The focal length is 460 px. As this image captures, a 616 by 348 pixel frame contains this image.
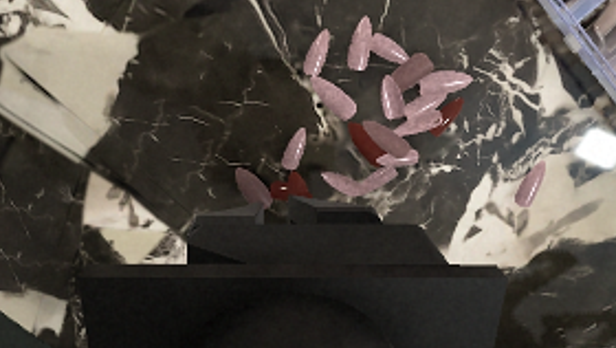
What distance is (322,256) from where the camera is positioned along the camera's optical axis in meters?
0.125

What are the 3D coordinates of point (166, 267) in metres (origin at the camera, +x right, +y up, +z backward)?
(-0.035, -0.023, -0.110)

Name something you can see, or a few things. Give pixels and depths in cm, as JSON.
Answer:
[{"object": "pink nail", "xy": [342, 109], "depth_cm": 21.6}]

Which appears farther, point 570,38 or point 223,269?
point 570,38

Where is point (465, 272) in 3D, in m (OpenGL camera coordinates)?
(0.037, -0.023, -0.117)

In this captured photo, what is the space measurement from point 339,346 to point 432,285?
0.097ft

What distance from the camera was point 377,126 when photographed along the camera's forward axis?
22.3 centimetres

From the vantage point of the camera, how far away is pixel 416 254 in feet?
0.406

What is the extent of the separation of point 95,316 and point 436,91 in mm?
173

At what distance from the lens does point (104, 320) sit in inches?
4.30

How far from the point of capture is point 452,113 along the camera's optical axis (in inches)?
8.82

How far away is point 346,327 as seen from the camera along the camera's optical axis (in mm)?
105

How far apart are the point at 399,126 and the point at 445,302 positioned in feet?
0.399

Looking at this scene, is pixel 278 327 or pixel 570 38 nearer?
pixel 278 327

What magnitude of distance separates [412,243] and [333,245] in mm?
21

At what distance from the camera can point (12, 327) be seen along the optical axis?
0.245 metres

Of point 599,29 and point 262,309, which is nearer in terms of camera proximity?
point 262,309

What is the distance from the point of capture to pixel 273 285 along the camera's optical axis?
0.110m
